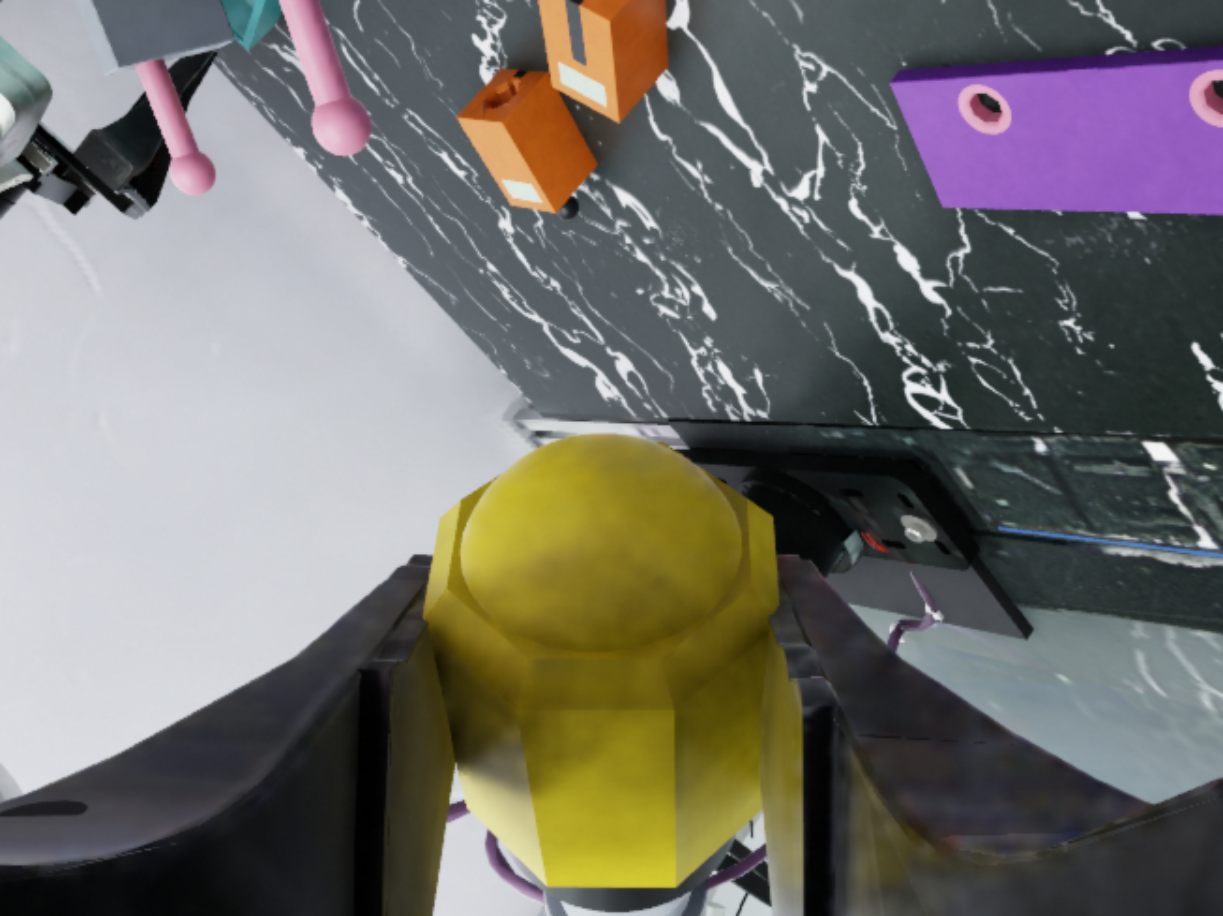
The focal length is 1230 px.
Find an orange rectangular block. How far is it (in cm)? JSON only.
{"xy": [525, 162], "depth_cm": 49.5}
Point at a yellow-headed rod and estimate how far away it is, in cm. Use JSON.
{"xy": [577, 738], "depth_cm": 11.9}
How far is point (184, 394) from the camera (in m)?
0.77
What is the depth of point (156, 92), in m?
0.22
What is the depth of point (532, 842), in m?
0.14
